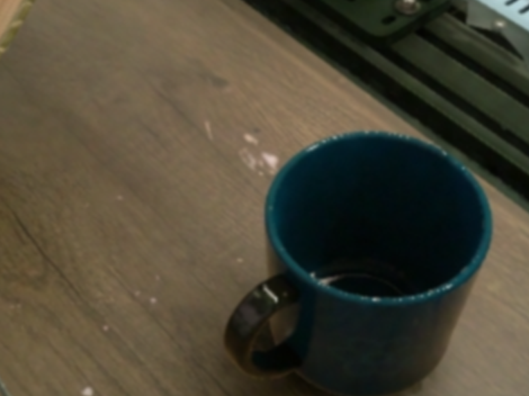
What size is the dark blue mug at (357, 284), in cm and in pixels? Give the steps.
Actual span: about 11.7 cm
Edges: (324, 390), (405, 135)
Span in pixels = sqrt((405 - 324)^2 + (390 - 135)^2) = 268 px
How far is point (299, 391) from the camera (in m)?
0.422
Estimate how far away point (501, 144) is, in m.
0.512
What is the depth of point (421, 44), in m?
0.566
